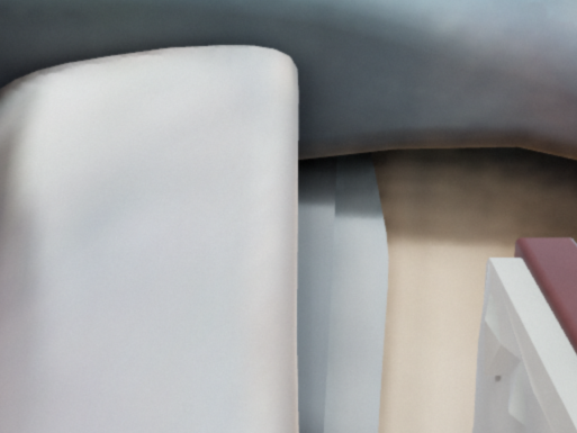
Q1. between the spot at <422, 334> and the spot at <186, 215> which is further from camera
Answer in a sentence.
A1. Of the two, the spot at <422, 334> and the spot at <186, 215>, the farther is the spot at <422, 334>.

Q2. 5 centimetres: is the spot at <141, 143> farther than that from the camera? Answer yes or no.
A2. yes

Q3. If I'm looking through this camera, how far away is the spot at <496, 372>? Answer in a sentence.
A3. The depth at the spot at <496, 372> is 7.8 centimetres.

